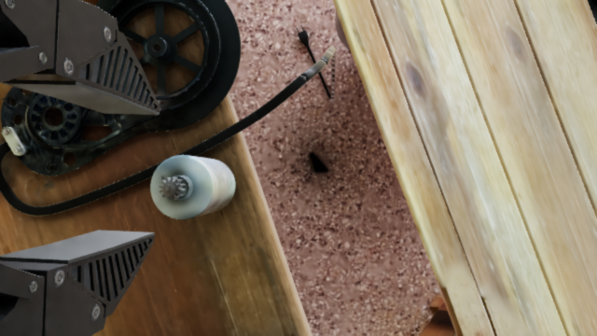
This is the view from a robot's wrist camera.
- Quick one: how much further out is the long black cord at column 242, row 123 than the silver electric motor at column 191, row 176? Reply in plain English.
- About 5.7 cm.
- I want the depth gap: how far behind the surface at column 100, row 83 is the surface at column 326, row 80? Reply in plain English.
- It's 90.1 cm farther away.
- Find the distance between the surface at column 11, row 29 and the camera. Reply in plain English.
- About 10.9 cm from the camera.
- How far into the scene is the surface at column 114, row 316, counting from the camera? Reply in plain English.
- Estimated at 29.8 cm.
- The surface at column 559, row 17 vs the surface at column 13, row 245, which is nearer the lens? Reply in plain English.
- The surface at column 13, row 245 is closer.
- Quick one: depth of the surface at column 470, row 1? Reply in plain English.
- Roughly 61.7 cm from the viewpoint.
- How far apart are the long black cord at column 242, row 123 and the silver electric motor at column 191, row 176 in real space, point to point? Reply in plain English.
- That's roughly 7.0 cm.
